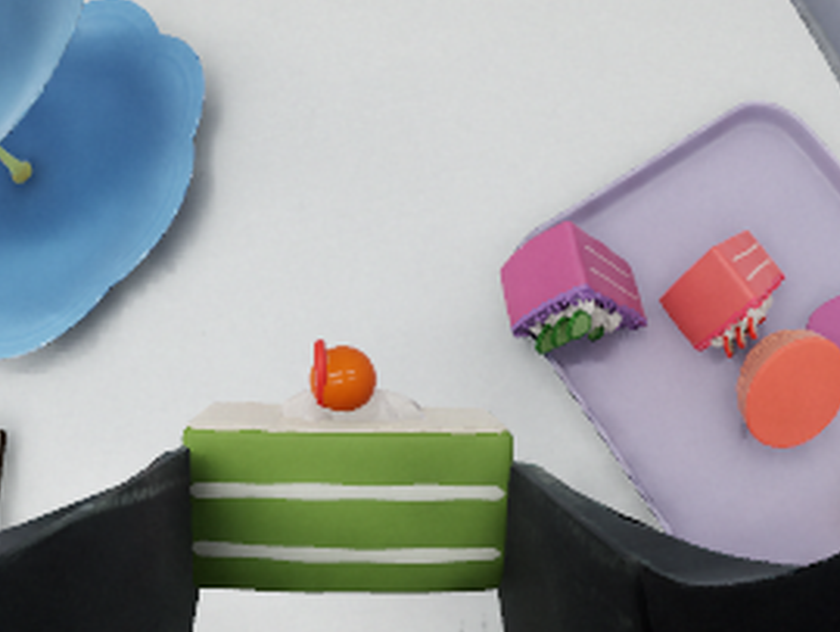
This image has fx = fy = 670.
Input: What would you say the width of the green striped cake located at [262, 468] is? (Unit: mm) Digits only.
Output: 62
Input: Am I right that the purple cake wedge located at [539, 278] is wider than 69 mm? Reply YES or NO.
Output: NO.
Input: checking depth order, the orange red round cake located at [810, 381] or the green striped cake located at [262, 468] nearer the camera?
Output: green striped cake
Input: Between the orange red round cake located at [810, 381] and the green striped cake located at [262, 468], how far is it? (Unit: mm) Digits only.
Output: 257
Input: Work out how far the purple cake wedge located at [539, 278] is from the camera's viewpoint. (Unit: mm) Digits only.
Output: 280
